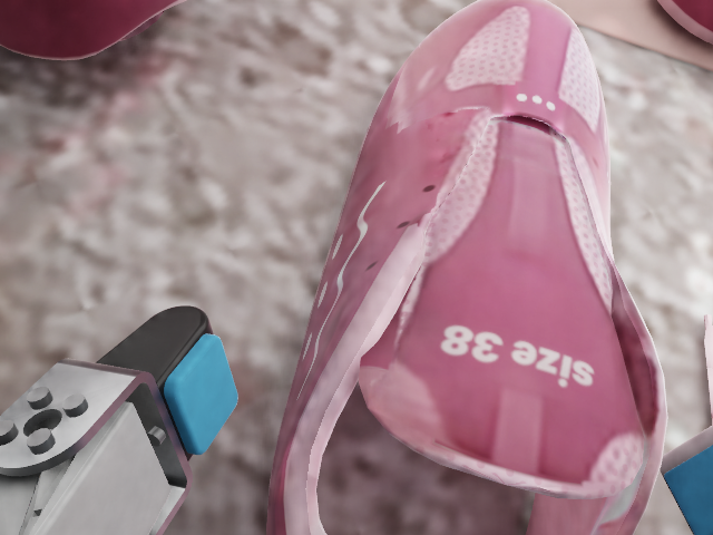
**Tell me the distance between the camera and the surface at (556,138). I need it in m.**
approx. 0.195 m

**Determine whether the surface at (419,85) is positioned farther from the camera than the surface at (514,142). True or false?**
true

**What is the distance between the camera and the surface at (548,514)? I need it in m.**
approx. 0.210 m

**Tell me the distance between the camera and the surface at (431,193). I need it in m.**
approx. 0.172 m

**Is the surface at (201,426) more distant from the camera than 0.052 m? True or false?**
true

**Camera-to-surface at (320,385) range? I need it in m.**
approx. 0.144 m

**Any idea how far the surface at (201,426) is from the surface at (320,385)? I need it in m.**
approx. 0.031 m

